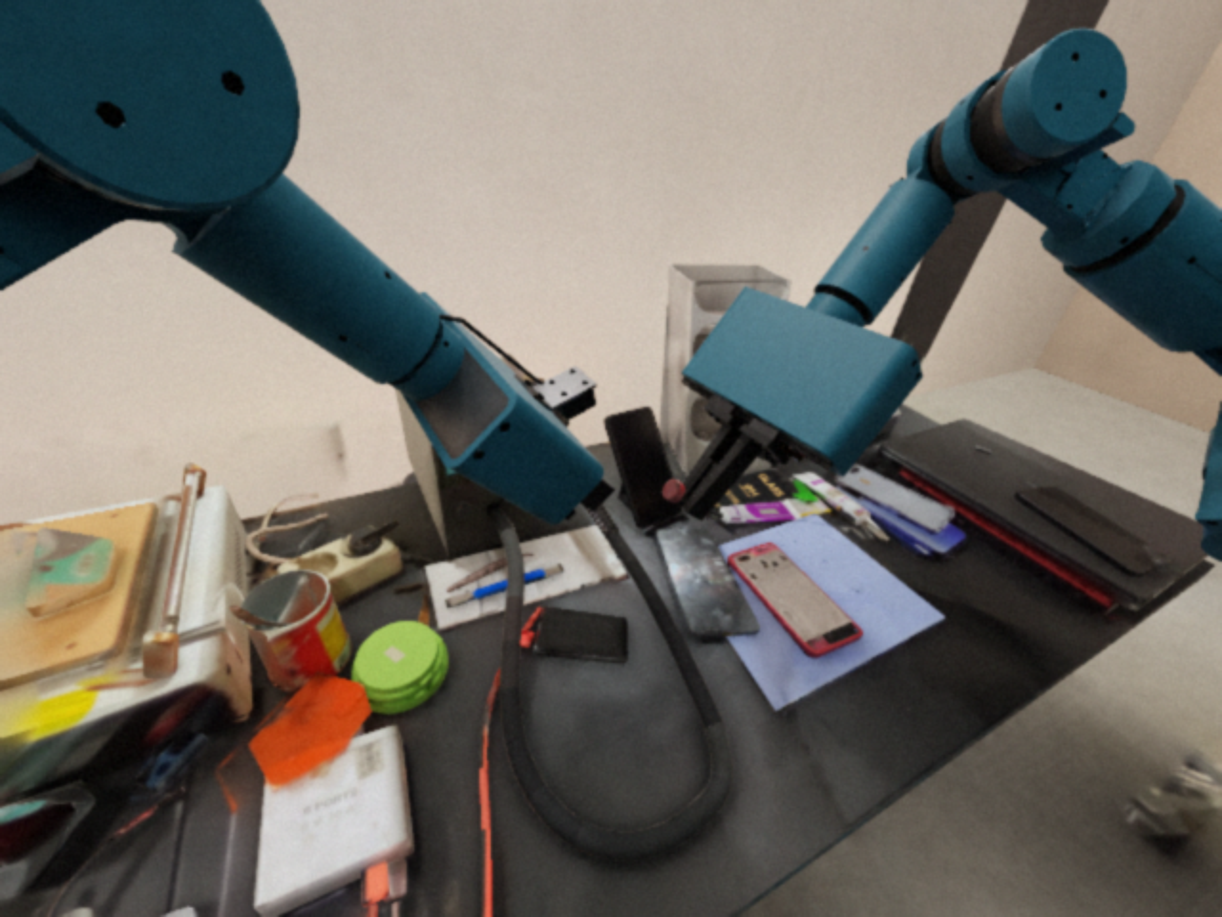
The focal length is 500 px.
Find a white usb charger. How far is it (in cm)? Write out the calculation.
Location: (306, 860)
Edges: (305, 773), (354, 880)
Size in pixels = √((354 − 305)² + (880 − 773)²) = 118 px
Real size ≈ 8.0 cm
Depth = focal length × real size ÷ size in pixels = 500 × 8.0 ÷ 118 = 33.9 cm
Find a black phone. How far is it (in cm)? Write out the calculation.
Location: (642, 478)
Edges: (626, 410), (660, 521)
Size in pixels = √((660 − 626)² + (521 − 410)²) = 116 px
Real size ≈ 15.2 cm
Depth = focal length × real size ÷ size in pixels = 500 × 15.2 ÷ 116 = 65.5 cm
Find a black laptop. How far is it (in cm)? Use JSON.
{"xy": [936, 459], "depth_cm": 75.9}
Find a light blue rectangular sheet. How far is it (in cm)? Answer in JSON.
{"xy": [896, 608], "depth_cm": 56.6}
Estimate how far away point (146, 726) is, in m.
0.386
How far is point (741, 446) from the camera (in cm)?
35.8
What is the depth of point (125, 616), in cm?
41.2
